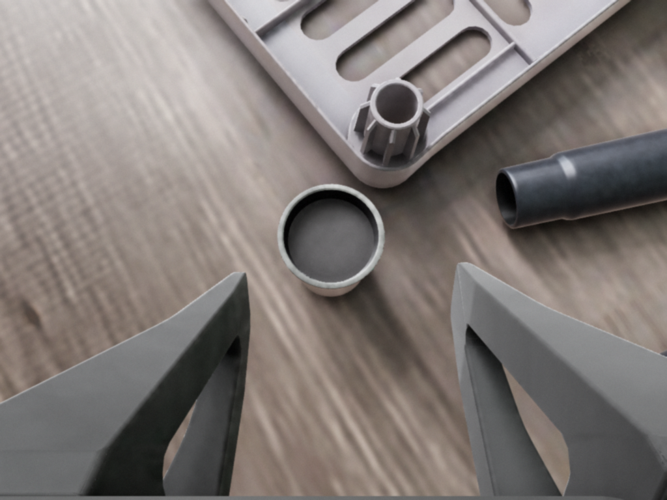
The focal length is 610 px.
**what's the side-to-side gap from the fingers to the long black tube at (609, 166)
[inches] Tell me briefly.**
Probably 3.1 inches to the right.

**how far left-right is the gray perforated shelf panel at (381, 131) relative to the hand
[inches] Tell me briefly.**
That's 0.4 inches to the right.

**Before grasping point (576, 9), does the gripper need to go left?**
no

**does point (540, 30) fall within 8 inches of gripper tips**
yes

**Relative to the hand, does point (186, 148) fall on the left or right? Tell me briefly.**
I'm going with left.

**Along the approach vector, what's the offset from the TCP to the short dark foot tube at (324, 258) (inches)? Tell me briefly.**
1.1 inches or so.

